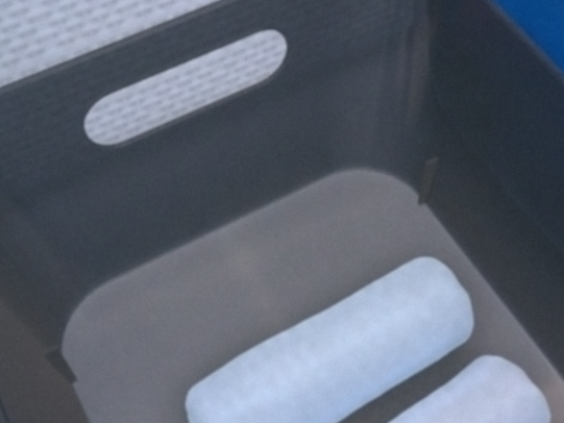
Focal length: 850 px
Looking through the camera, the white bandage roll at (x=279, y=400) is about 0.21 m away.
The point at (x=379, y=391) and the white bandage roll at (x=279, y=400) are 0.03 m apart.
Between the point at (x=126, y=131) and the point at (x=1, y=34), the greater distance from the camera belongs to the point at (x=126, y=131).
The image puts the point at (x=379, y=391) at a depth of 0.22 m.
Seen from the camera, the point at (x=92, y=110) lies at a depth of 0.26 m.
From the viewpoint of this photo, the point at (x=84, y=25) is 0.24 m away.
